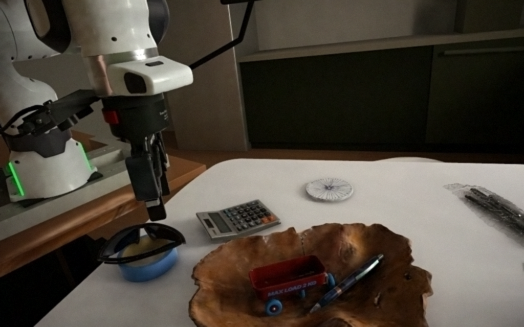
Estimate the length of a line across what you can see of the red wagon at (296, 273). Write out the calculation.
Actual size ≈ 10.0 cm
Edge pixels: (257, 298), (319, 259)
Size in the image = √((319 − 257)² + (298 − 259)²) = 73 px
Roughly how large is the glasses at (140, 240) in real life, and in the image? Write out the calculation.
Actual size ≈ 12.7 cm
Edge pixels: (98, 253), (178, 230)
Size in the image = √((178 − 98)² + (253 − 230)²) = 83 px
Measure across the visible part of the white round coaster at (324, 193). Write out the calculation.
Actual size ≈ 10.1 cm
Edge pixels: (306, 189), (352, 189)
Size in the image = 352 − 306 = 46 px
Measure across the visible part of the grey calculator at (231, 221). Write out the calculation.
Actual size ≈ 13.9 cm
Edge pixels: (204, 228), (273, 213)
Size in the image = √((273 − 204)² + (228 − 213)²) = 71 px
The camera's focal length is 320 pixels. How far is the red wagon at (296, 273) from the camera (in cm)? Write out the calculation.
Distance from the camera = focal length × actual size ÷ size in the image = 320 × 10.0 ÷ 73 = 43.8 cm
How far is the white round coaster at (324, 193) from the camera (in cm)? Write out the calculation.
Distance from the camera = focal length × actual size ÷ size in the image = 320 × 10.1 ÷ 46 = 70.3 cm
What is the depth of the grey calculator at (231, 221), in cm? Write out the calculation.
Distance from the camera = focal length × actual size ÷ size in the image = 320 × 13.9 ÷ 71 = 62.6 cm
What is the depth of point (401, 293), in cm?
38.7
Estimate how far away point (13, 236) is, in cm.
64.3
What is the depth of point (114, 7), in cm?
34.6
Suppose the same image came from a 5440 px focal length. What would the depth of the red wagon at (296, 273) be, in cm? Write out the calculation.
Distance from the camera = focal length × actual size ÷ size in the image = 5440 × 10.0 ÷ 73 = 745.2 cm
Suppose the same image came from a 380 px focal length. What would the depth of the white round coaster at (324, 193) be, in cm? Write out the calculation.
Distance from the camera = focal length × actual size ÷ size in the image = 380 × 10.1 ÷ 46 = 83.4 cm
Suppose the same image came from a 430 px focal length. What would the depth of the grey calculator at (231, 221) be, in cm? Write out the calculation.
Distance from the camera = focal length × actual size ÷ size in the image = 430 × 13.9 ÷ 71 = 84.2 cm
